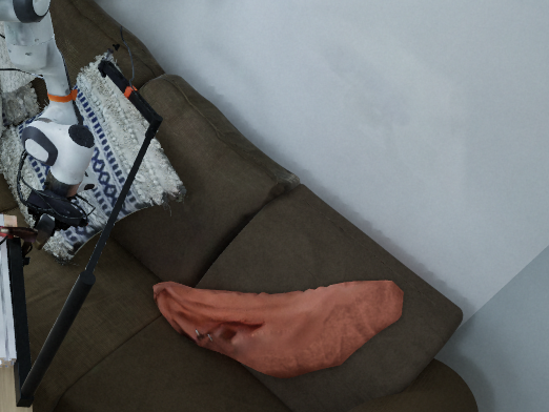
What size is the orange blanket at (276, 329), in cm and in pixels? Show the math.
True size ≈ 57.0 cm
Opposite edges: (176, 330), (382, 329)
Size in the image = √((382 - 176)² + (330 - 329)²) = 206 px
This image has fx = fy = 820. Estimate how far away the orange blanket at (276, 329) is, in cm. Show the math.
Depth = focal length × true size / size in the image = 820 × 57.0 / 206 = 226.9 cm
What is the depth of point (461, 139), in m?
2.232
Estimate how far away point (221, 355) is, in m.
2.370
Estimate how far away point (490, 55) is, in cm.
210.2
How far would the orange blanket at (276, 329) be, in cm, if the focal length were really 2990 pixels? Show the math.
Depth = focal length × true size / size in the image = 2990 × 57.0 / 206 = 827.3 cm
